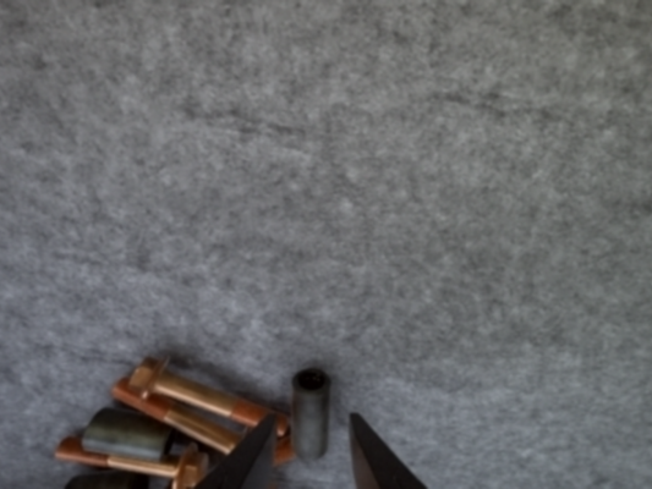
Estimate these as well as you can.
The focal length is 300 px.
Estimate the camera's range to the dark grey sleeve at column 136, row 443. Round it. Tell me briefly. That's 13 cm.
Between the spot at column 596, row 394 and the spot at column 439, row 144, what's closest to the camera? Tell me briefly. Closer: the spot at column 439, row 144
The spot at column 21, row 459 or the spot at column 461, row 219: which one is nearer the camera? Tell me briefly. Pretty sure it's the spot at column 461, row 219.
